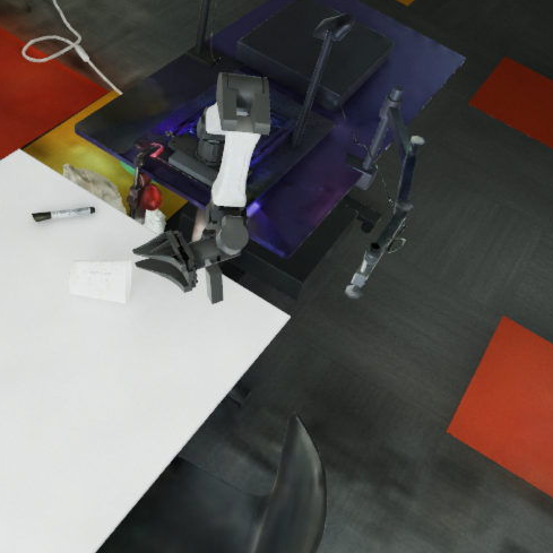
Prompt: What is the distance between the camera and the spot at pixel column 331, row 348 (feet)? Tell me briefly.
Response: Close to 8.4 feet.

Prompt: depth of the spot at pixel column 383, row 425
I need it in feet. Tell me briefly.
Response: I'd say 7.9 feet.

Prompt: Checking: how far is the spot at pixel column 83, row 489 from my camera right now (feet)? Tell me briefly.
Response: Roughly 4.3 feet.

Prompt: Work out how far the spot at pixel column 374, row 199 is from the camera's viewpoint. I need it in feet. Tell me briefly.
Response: It's about 10.2 feet away.

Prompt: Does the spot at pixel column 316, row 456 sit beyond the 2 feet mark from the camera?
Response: Yes.

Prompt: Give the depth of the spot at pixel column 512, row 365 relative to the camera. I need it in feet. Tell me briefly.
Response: It's 8.8 feet away.

